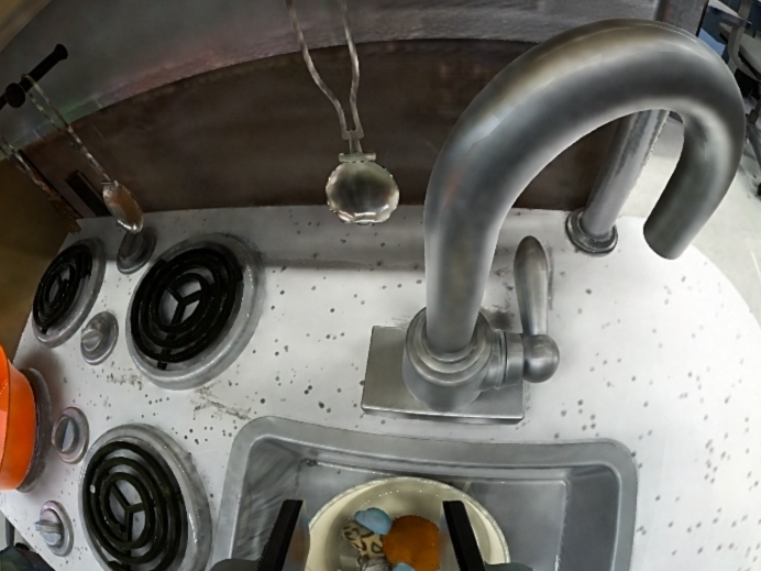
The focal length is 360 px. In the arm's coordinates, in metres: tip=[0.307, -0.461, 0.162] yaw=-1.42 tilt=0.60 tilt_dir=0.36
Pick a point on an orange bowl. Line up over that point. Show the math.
Orange bowl: pixel (6, 396)
Spot straight below the gripper: (407, 490)
Error right in the image ~ -0.406 m
Error up in the image ~ 0.016 m
Image right, in the arm's axes = (cos(yaw), sin(yaw)) = (cos(-1.42), sin(-1.42)) = (0.150, -0.989)
Image up, in the arm's axes = (-sin(yaw), cos(yaw)) = (0.989, 0.150)
Move = error right * image right + error up * image up = -0.406 * (0.150, -0.989) + 0.016 * (0.989, 0.150) = (-0.045, 0.404) m
Target = tip + move = (0.307, -0.461) + (-0.045, 0.404) = (0.262, -0.057) m
Length of the move = sqrt((-0.045)**2 + 0.404**2) = 0.406 m
Lined up before the move (within 0.02 m)? 0.406 >= 0.02, so no
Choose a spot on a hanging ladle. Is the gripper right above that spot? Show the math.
Hanging ladle: pixel (370, 193)
Spot straight below the gripper: (407, 490)
Error right in the image ~ -0.006 m
Error up in the image ~ 0.153 m
Image right, in the arm's axes = (cos(yaw), sin(yaw)) = (cos(-1.42), sin(-1.42)) = (0.150, -0.989)
Image up, in the arm's axes = (-sin(yaw), cos(yaw)) = (0.989, 0.150)
Move = error right * image right + error up * image up = -0.006 * (0.150, -0.989) + 0.153 * (0.989, 0.150) = (0.150, 0.029) m
Target = tip + move = (0.307, -0.461) + (0.150, 0.029) = (0.457, -0.432) m
Length of the move = sqrt(0.150**2 + 0.029**2) = 0.153 m
Lined up (within 0.02 m)? 0.153 >= 0.02, so no
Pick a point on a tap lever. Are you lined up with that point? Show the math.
Tap lever: pixel (538, 364)
Spot straight below the gripper: (407, 490)
Error right in the image ~ 0.070 m
Error up in the image ~ 0.060 m
Image right, in the arm's axes = (cos(yaw), sin(yaw)) = (cos(-1.42), sin(-1.42)) = (0.150, -0.989)
Image up, in the arm's axes = (-sin(yaw), cos(yaw)) = (0.989, 0.150)
Move = error right * image right + error up * image up = 0.070 * (0.150, -0.989) + 0.060 * (0.989, 0.150) = (0.070, -0.060) m
Target = tip + move = (0.307, -0.461) + (0.070, -0.060) = (0.377, -0.521) m
Length of the move = sqrt(0.070**2 + (-0.060)**2) = 0.092 m
Lined up (within 0.02 m)? 0.092 >= 0.02, so no
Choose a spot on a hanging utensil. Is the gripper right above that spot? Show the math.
Hanging utensil: pixel (123, 197)
Spot straight below the gripper: (407, 490)
Error right in the image ~ -0.200 m
Error up in the image ~ 0.183 m
Image right, in the arm's axes = (cos(yaw), sin(yaw)) = (cos(-1.42), sin(-1.42)) = (0.150, -0.989)
Image up, in the arm's axes = (-sin(yaw), cos(yaw)) = (0.989, 0.150)
Move = error right * image right + error up * image up = -0.200 * (0.150, -0.989) + 0.183 * (0.989, 0.150) = (0.151, 0.225) m
Target = tip + move = (0.307, -0.461) + (0.151, 0.225) = (0.458, -0.236) m
Length of the move = sqrt(0.151**2 + 0.225**2) = 0.271 m
Lined up (within 0.02 m)? 0.271 >= 0.02, so no
